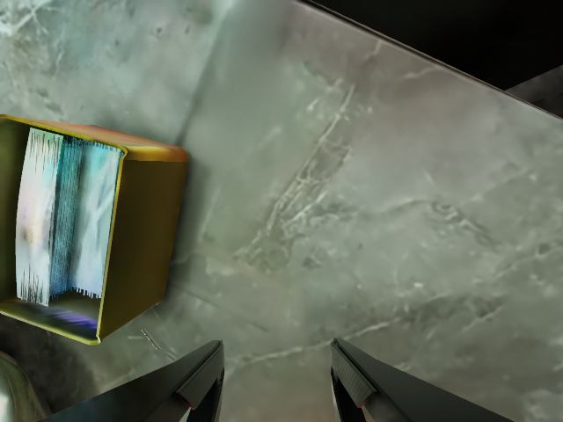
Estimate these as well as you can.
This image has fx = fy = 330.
Estimate depth: point (249, 17). Roughly 19.5 cm
How long would a straight line from point (294, 339) to point (544, 108) be? Roughly 39.2 cm
point (0, 122) further than 24 cm from cam
Reply YES or NO. NO
Estimate depth: point (407, 78). Roughly 18.4 cm
Depth order question: does point (276, 65) come after point (544, 108) going away from the camera? Reply YES or NO. NO
distance from camera to point (294, 339)? Roughly 22.0 cm
Depth to point (457, 272), please. Roughly 19.4 cm
